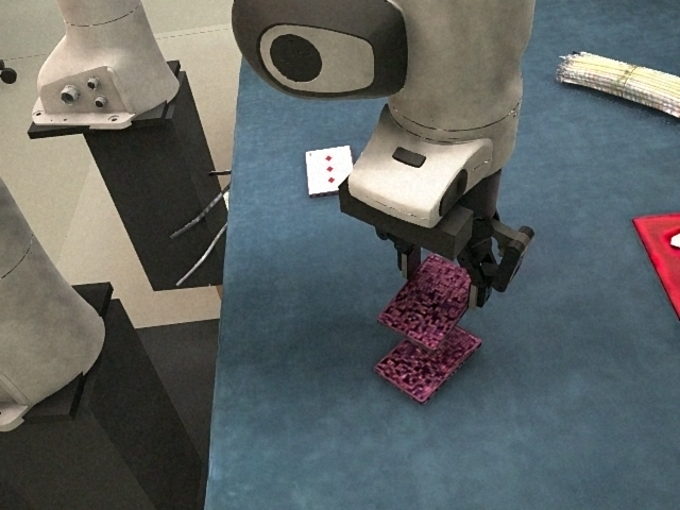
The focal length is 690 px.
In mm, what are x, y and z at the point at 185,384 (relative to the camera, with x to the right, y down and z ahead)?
(-306, 256, 1367)

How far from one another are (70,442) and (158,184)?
50.3cm

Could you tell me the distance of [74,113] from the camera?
3.377 ft

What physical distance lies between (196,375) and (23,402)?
73.8 centimetres

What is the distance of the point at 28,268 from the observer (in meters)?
0.611

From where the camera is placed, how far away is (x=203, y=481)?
3.969ft

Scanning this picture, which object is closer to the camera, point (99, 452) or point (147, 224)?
point (99, 452)

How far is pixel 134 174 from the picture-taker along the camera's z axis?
109.4 cm

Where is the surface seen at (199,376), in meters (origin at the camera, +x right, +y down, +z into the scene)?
(-0.281, 0.242, 1.376)

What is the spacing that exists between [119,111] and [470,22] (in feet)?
2.489

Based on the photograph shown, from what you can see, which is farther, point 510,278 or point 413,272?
point 413,272

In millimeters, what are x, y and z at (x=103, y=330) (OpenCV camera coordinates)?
(-246, 79, 718)

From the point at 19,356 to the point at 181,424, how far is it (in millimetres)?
343

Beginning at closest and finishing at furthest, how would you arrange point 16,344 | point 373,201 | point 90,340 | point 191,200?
point 373,201 < point 16,344 < point 90,340 < point 191,200

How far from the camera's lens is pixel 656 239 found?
724 millimetres

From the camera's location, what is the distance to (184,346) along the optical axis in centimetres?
143.6

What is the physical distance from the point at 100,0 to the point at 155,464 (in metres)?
0.604

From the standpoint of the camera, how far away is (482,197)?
19.28 inches

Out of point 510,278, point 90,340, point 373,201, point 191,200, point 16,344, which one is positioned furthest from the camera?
point 191,200

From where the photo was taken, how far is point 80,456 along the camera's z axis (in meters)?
0.727

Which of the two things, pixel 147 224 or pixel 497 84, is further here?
pixel 147 224

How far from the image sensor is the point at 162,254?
3.990 ft
